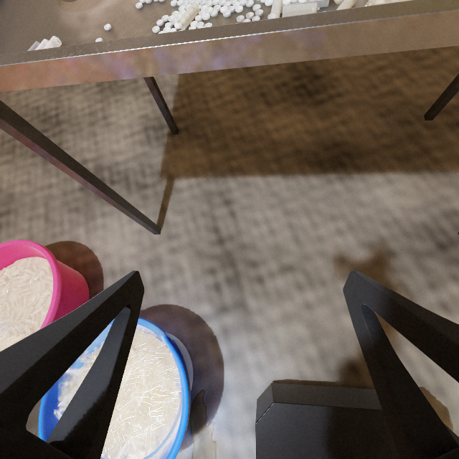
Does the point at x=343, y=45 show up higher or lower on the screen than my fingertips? higher
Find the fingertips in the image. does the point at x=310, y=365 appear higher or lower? lower
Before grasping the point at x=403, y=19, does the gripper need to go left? no
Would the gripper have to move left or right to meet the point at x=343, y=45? right
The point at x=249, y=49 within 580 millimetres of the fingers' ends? yes
